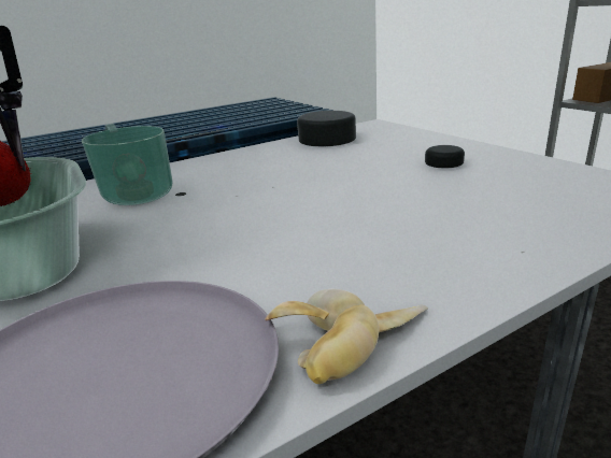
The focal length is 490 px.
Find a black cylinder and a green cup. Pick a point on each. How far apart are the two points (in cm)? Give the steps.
Black cylinder: at (344, 131), depth ≈ 100.6 cm
Green cup: at (124, 173), depth ≈ 72.1 cm
Offset in the image plane ≈ 35.9 cm
Depth offset = 100.6 − 72.1 = 28.5 cm
Total distance = √(offset in the image plane² + depth offset²) = √(35.9² + 28.5²) = 45.8 cm
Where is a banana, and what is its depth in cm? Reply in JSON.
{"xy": [343, 310], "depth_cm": 41.3}
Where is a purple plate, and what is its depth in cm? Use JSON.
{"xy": [113, 359], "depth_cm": 41.9}
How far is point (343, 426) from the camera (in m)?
0.367
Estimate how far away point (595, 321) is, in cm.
168.8
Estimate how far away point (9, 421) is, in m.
0.361
